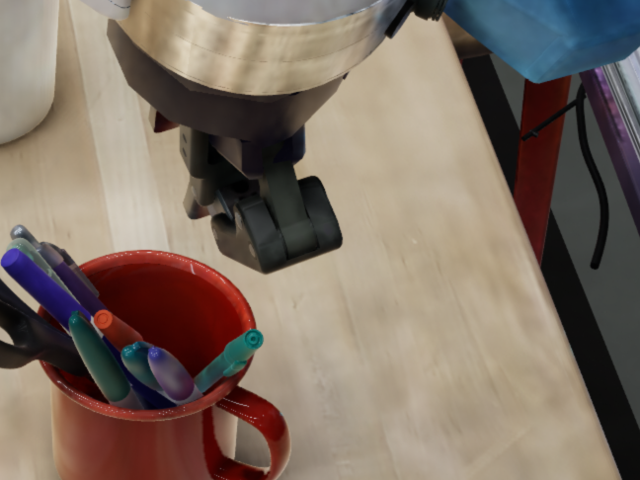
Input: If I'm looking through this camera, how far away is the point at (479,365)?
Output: ~873mm
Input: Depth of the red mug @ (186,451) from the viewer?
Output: ~764mm
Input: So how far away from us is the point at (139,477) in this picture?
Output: ~769mm
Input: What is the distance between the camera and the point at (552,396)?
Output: ~864mm
